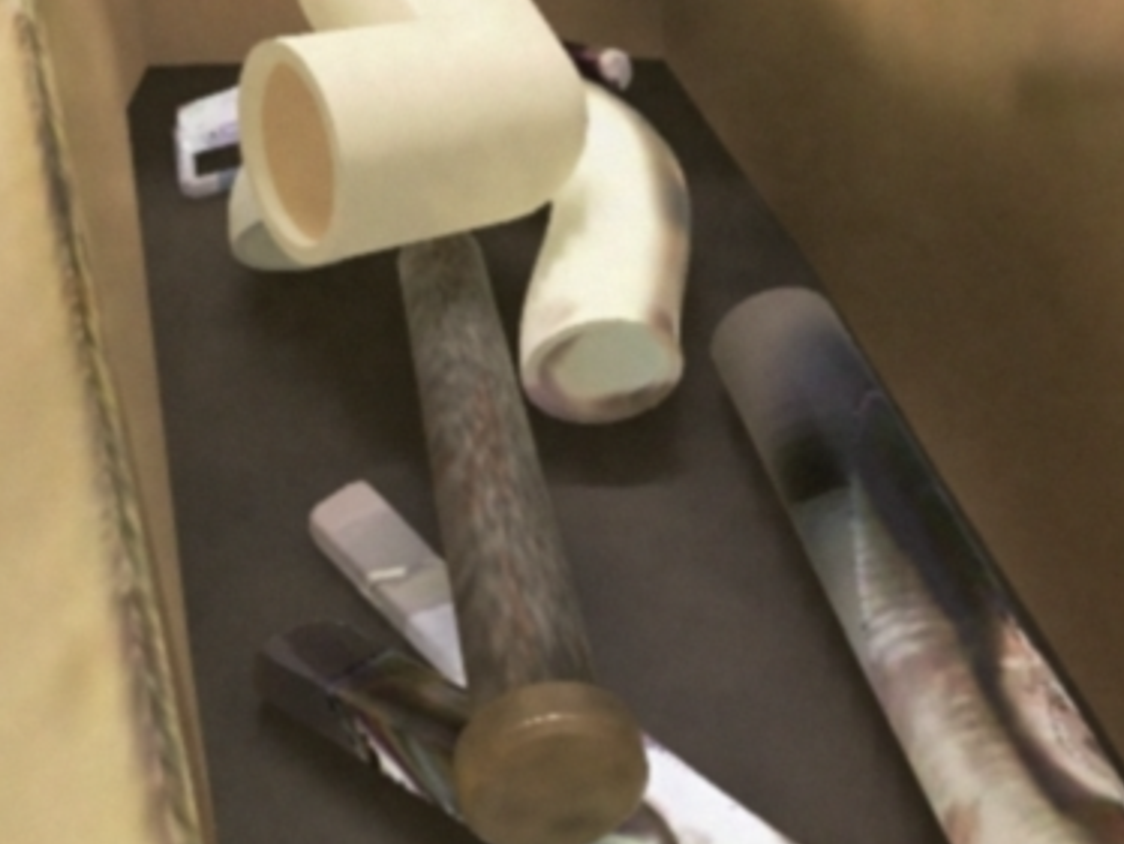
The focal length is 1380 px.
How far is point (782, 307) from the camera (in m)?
0.250
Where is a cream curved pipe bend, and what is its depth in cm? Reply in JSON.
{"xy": [611, 298], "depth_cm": 23.9}
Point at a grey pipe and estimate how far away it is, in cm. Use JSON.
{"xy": [960, 698], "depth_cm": 18.9}
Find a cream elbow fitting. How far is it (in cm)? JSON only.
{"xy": [344, 121], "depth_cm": 22.0}
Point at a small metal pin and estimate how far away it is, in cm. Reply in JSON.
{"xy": [527, 731], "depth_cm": 15.3}
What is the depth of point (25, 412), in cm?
7.3
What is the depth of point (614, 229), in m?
0.255
